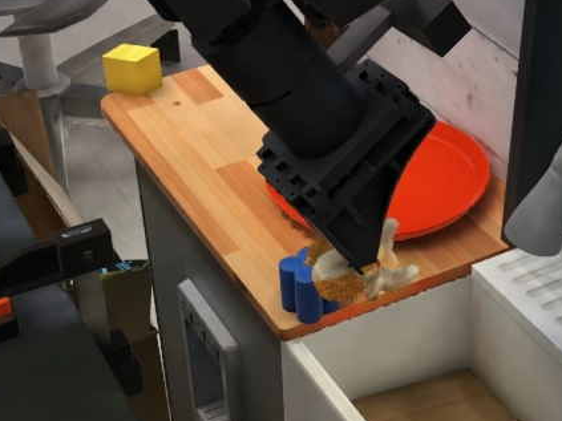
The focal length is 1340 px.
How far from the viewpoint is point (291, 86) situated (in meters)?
0.78

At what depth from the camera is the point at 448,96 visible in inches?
46.04

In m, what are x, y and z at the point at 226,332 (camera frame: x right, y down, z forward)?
(-0.047, 0.105, 1.156)

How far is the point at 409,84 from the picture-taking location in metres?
1.23

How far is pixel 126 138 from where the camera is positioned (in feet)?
3.99

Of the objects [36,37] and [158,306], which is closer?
[158,306]

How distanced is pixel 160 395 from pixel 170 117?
1.489ft

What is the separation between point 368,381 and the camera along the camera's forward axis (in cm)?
105.4

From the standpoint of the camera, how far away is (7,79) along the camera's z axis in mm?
2195

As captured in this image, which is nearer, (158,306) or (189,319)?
(189,319)

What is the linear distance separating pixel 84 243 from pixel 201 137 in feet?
1.42

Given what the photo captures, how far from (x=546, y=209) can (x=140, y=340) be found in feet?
2.56

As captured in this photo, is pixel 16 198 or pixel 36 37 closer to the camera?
pixel 16 198

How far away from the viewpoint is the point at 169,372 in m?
1.40

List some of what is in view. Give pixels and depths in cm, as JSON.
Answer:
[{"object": "grey faucet", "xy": [553, 209], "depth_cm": 82.1}, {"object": "yellow block", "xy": [125, 72], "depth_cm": 126.4}]

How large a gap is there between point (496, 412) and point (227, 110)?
0.38 m

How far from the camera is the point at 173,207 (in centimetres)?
119.5

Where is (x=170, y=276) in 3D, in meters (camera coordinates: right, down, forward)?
(-0.105, 0.063, 1.278)
